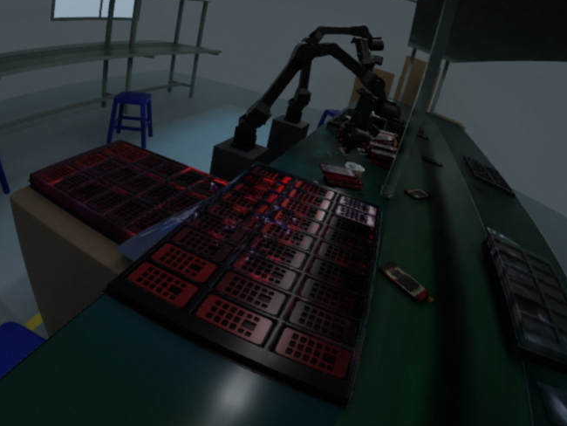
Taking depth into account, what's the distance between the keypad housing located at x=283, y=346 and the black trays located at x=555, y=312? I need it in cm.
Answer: About 69.3 cm
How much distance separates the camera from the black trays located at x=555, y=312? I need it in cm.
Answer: About 61.8 cm
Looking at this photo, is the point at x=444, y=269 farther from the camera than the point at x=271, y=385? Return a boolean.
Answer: True
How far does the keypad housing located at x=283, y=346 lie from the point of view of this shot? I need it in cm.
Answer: About 44.5 cm
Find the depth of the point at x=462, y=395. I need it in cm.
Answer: About 43.9 cm
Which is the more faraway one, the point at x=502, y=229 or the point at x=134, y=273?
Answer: The point at x=502, y=229
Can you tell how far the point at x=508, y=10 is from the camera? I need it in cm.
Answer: About 60.7 cm
